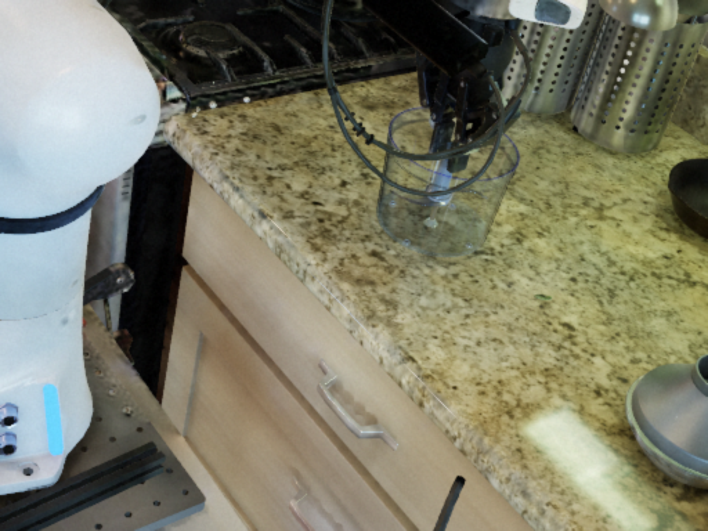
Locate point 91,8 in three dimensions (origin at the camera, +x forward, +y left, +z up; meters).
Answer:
(0.697, 0.158, 0.155)

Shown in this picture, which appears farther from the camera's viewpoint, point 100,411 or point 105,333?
point 105,333

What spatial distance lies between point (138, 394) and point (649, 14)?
0.664 m

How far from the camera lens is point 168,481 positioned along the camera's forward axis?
0.936 m

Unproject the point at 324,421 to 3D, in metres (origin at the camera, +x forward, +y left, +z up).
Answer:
(1.222, 0.031, -0.165)

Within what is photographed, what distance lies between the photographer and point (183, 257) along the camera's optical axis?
140.5cm

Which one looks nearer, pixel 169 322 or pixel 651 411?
pixel 651 411

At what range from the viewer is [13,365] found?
0.845 m

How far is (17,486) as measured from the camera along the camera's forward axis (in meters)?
0.876

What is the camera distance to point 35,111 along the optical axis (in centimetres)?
65.4

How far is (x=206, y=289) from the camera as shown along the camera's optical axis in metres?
1.354

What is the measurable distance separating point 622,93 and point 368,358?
0.505 meters

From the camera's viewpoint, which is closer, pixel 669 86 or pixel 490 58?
pixel 490 58

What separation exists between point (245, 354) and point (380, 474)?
0.810 feet

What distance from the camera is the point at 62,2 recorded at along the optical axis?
68.8 cm

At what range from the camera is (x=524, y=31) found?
140.6 centimetres

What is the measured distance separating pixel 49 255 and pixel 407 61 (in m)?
0.781
